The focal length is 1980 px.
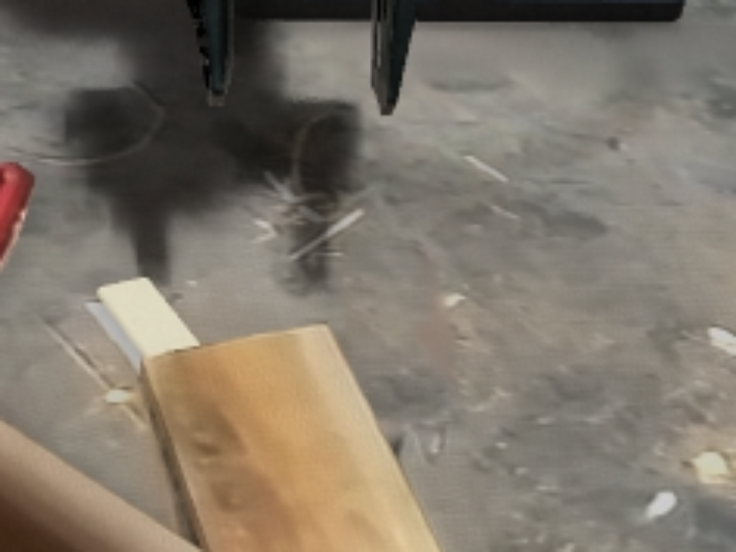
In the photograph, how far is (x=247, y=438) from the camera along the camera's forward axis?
24.29 inches

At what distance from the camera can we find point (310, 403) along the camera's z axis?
630mm

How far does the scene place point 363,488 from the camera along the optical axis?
1.981ft

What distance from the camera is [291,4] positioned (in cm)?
83.3
